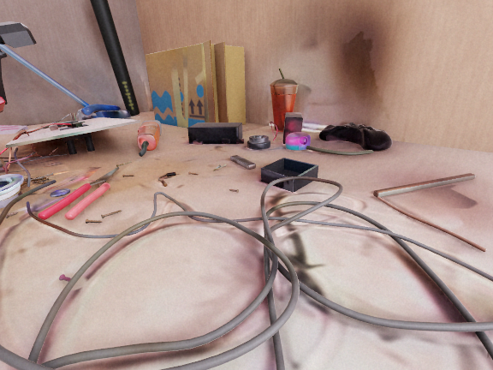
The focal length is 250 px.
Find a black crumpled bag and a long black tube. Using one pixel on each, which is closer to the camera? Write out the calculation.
Black crumpled bag: at (359, 132), depth ≈ 66.3 cm
Long black tube: at (101, 5), depth ≈ 108.2 cm
Comparison: 66.3 < 108.2
Answer: black crumpled bag
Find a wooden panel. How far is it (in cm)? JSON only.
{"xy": [84, 132], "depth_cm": 52.2}
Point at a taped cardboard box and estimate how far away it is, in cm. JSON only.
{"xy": [209, 74], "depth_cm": 79.6}
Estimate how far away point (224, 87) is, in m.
0.819
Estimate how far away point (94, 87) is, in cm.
128.5
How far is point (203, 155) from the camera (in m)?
0.613
